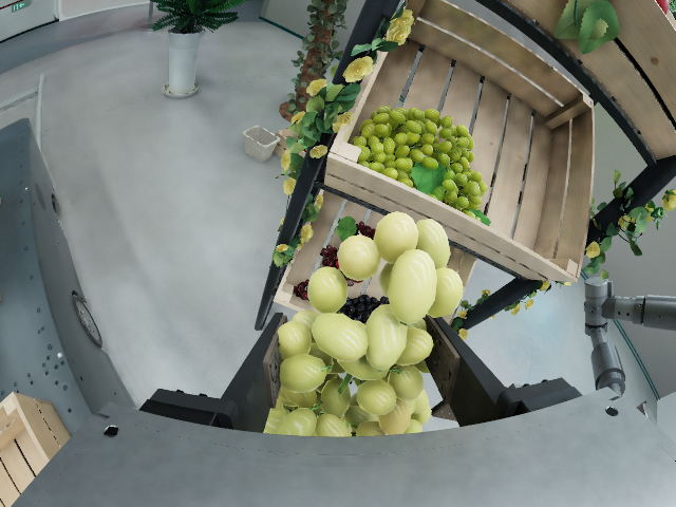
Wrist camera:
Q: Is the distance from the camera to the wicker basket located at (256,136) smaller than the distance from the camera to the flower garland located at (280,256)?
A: No.
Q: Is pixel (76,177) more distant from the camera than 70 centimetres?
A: Yes.
